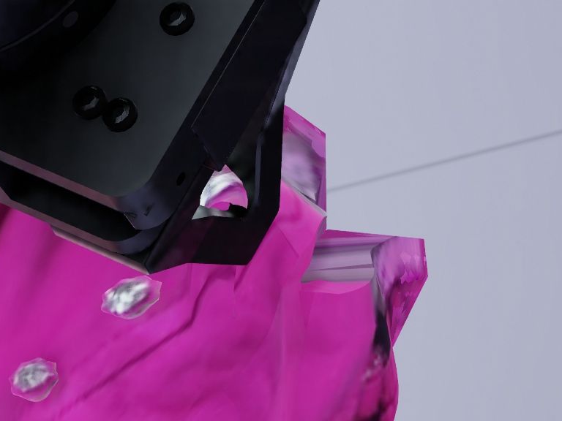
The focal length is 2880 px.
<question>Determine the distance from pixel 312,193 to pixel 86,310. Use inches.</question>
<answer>3.4</answer>
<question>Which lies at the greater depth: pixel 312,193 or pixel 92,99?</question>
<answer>pixel 312,193</answer>
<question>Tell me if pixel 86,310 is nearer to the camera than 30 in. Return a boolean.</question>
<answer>True</answer>
